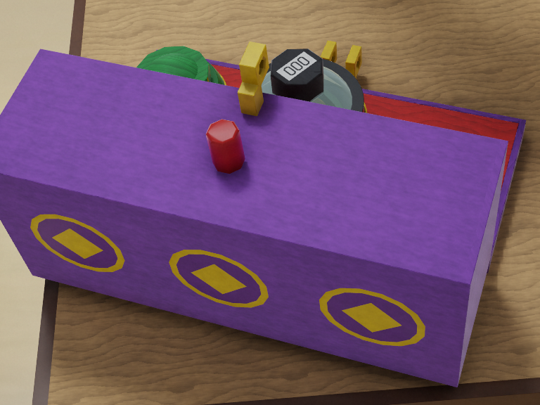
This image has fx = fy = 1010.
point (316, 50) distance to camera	71.5 centimetres
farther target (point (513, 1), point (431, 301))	Point (513, 1)
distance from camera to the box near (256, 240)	47.8 centimetres
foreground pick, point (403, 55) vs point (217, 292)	Point (217, 292)
